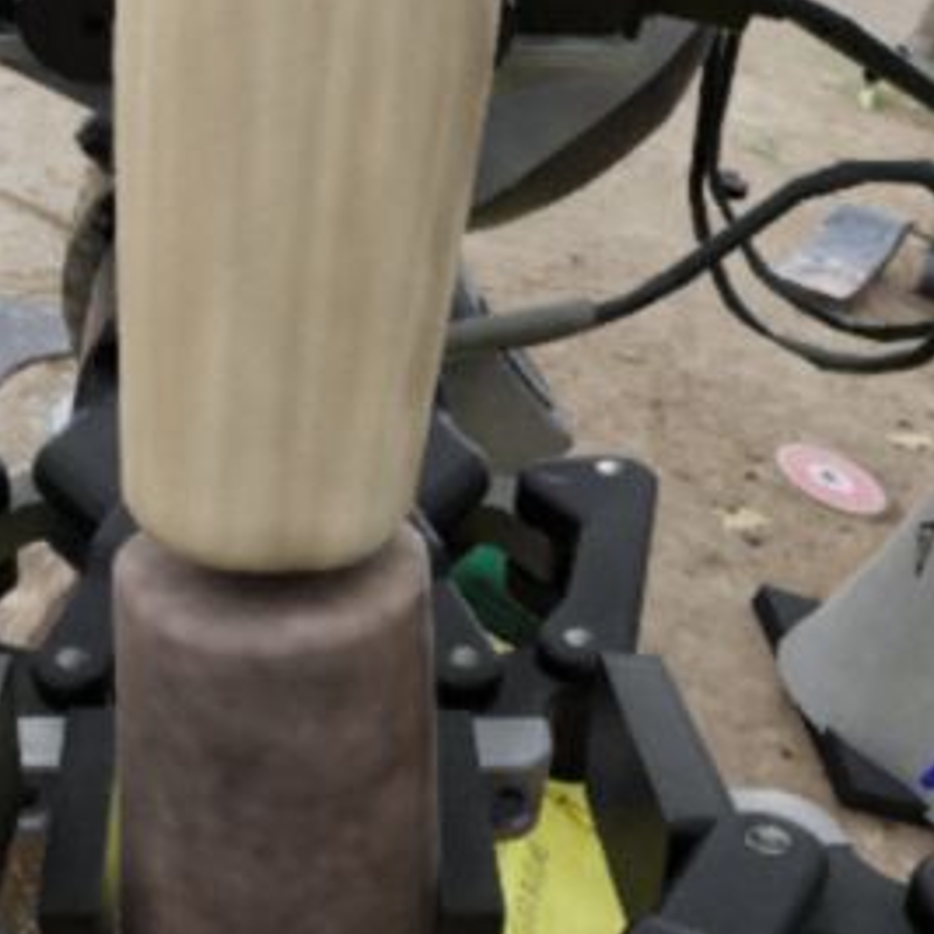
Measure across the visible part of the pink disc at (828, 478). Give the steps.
Actual span: about 8.8 cm
Opposite edges: (776, 447), (884, 512)
Apparent span = sqrt((884 - 776)^2 + (512 - 447)^2) = 126 px
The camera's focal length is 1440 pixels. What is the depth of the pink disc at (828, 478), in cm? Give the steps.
Distance = focal length * actual span / apparent span = 1440 * 8.8 / 126 = 100.6 cm
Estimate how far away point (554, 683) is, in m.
0.218
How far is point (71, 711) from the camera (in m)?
0.207
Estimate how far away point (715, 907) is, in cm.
13.1
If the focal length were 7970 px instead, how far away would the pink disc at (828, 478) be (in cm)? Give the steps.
Distance = focal length * actual span / apparent span = 7970 * 8.8 / 126 = 556.6 cm
